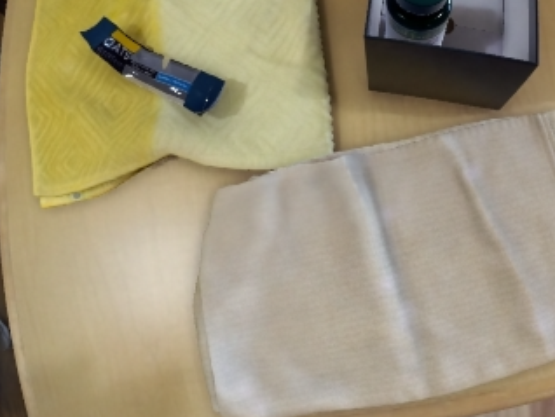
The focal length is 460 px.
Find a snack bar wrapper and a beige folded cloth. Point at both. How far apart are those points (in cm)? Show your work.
Snack bar wrapper: pixel (105, 35), depth ≈ 38.8 cm
Beige folded cloth: pixel (283, 330), depth ≈ 37.7 cm
Offset across the image ≈ 31.9 cm
Depth offset = 38.8 - 37.7 = 1.1 cm
Straight-line distance = √(offset across the image² + depth offset²) = √(31.9² + 1.1²) = 31.9 cm
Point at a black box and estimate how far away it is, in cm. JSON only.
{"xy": [482, 28], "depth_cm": 38.6}
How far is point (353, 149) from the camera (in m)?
0.386
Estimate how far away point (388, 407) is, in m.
0.371
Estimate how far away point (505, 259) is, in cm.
35.5
